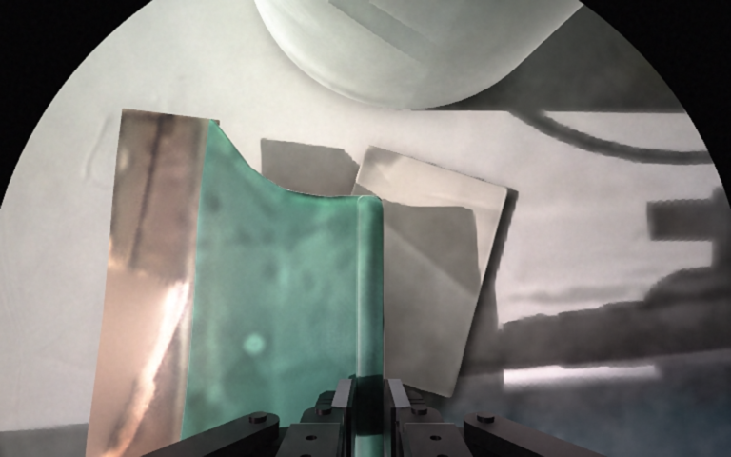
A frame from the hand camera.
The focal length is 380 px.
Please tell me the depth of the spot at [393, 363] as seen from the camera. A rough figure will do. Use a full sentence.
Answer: The range from the camera to the spot at [393, 363] is 21 centimetres.
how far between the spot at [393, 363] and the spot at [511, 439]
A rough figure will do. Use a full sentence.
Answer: The spot at [393, 363] and the spot at [511, 439] sit about 12 centimetres from each other.
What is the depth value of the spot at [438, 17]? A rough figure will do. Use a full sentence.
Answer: The spot at [438, 17] appears at a camera distance of 14 centimetres.
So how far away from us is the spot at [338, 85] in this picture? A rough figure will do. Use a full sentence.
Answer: The picture puts the spot at [338, 85] at a depth of 23 centimetres.
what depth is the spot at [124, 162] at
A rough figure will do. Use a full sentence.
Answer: From the lens, the spot at [124, 162] is about 18 centimetres away.
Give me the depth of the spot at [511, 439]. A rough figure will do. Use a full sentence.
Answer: The spot at [511, 439] lies at roughly 9 centimetres from the camera.
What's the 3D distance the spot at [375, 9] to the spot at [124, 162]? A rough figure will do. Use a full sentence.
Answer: A string stretched from the spot at [375, 9] to the spot at [124, 162] would measure 13 centimetres.
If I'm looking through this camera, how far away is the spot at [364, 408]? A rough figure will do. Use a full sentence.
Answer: As far as I can tell, the spot at [364, 408] is 15 centimetres from the camera.
